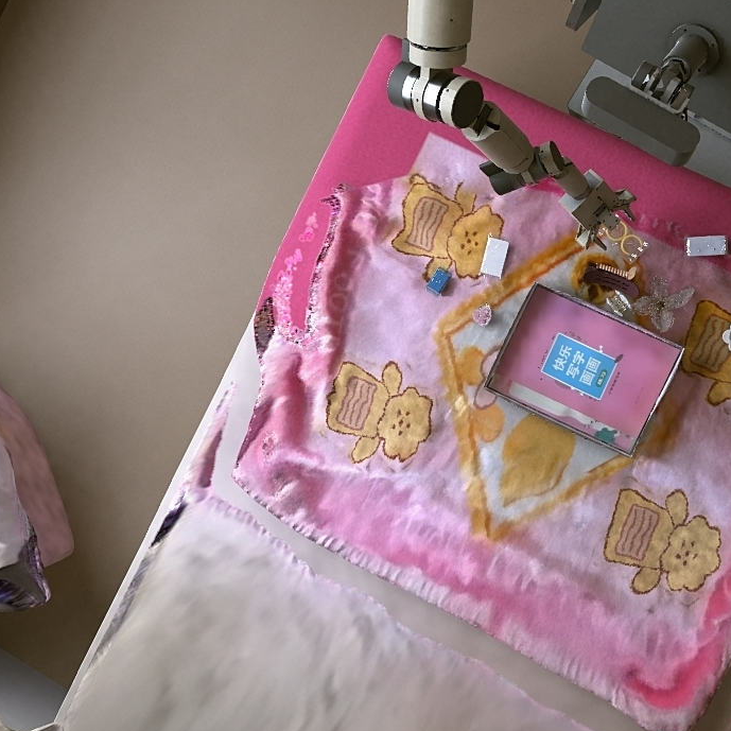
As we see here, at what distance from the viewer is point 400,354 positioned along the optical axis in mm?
2293

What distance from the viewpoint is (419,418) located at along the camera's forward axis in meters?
2.284

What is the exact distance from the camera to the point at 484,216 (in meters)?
2.263

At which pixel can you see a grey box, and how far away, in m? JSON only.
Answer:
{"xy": [564, 295], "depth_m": 2.225}

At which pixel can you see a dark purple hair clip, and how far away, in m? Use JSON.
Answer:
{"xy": [631, 290], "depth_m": 2.180}

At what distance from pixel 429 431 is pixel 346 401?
0.589 feet

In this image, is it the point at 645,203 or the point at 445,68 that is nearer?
the point at 445,68

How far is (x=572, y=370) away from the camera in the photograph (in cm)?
221.4

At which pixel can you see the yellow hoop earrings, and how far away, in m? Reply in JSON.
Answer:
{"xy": [624, 247], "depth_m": 2.194}

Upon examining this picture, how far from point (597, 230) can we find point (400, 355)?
0.466 metres

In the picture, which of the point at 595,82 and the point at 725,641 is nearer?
the point at 595,82

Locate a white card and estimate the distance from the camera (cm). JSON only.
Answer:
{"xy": [491, 268], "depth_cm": 224.9}

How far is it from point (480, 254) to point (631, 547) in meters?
0.644

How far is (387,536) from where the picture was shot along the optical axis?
230.1cm

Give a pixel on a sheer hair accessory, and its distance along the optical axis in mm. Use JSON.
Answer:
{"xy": [661, 314], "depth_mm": 2177}

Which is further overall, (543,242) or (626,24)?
(543,242)

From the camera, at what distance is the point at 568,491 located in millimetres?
2220

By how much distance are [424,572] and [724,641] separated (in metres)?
0.580

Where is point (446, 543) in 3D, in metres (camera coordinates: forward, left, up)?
(2.269, -0.161, -0.355)

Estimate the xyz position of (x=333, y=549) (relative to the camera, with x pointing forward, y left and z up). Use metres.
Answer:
(2.314, 0.065, -0.373)

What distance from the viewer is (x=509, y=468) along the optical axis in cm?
224.4

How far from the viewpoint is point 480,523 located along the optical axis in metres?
2.252
